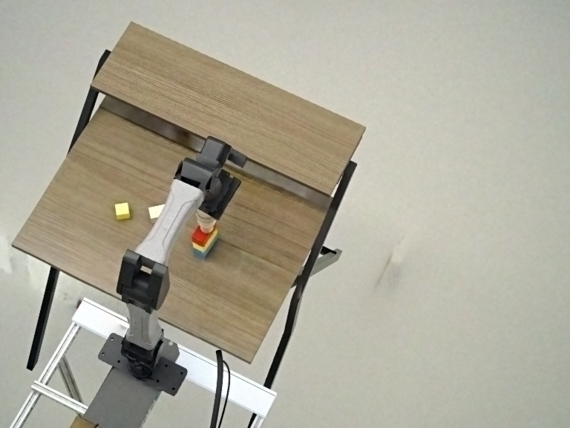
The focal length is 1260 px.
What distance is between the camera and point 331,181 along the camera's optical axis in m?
2.913

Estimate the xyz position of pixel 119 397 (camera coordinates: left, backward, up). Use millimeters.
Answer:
(370, -2828, -412)

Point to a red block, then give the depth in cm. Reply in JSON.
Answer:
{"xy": [202, 240], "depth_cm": 288.8}

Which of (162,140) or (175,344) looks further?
(162,140)

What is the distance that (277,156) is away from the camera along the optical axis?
2.934 metres

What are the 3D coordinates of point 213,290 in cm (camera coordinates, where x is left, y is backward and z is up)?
(16.7, -293.5, -17.7)

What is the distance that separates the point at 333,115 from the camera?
298.4 cm

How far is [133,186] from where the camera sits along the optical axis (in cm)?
303.4

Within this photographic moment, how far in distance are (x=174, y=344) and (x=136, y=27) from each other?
77.9cm

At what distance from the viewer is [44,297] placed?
135.48 inches

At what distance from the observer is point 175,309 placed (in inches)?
114.63

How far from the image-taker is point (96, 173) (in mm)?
3044

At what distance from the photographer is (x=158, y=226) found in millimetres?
2505

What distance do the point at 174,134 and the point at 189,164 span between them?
1.789ft

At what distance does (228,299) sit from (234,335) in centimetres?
8.8

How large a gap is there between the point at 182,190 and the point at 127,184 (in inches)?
20.78
